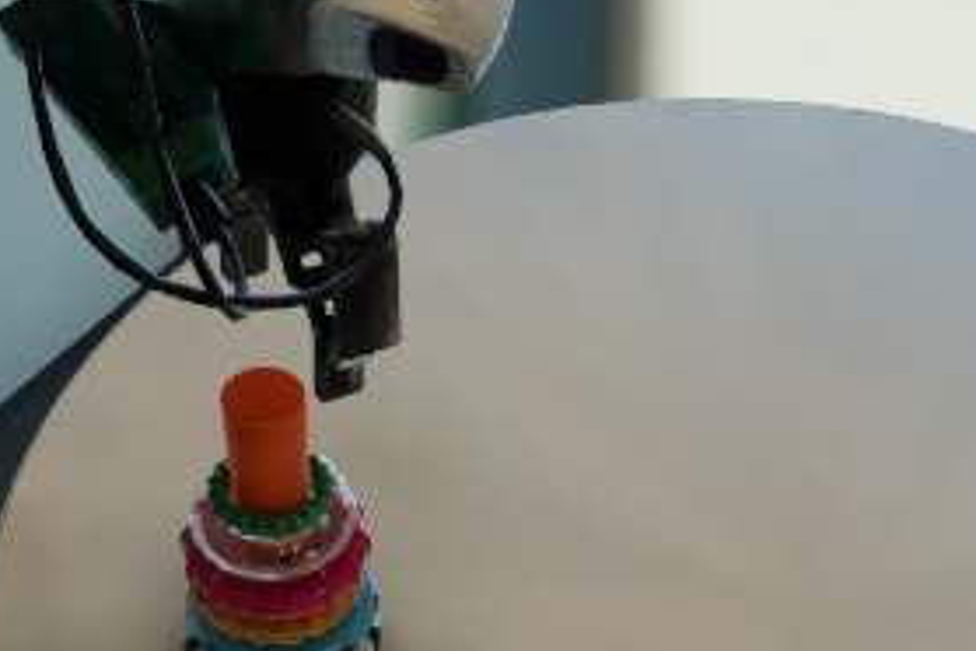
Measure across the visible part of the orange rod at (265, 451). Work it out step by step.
Real span ≈ 7.8 cm
Endpoints: (262, 367), (268, 520)
Apparent span = √((268 − 262)² + (520 − 367)²) = 153 px
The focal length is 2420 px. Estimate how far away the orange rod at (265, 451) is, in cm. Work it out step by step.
Distance = focal length × real span ÷ apparent span = 2420 × 7.8 ÷ 153 = 123.4 cm
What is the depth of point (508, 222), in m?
1.550
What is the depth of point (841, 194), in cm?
160.1
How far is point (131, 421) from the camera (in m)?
1.404
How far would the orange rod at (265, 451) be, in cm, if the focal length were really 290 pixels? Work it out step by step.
Distance = focal length × real span ÷ apparent span = 290 × 7.8 ÷ 153 = 14.8 cm
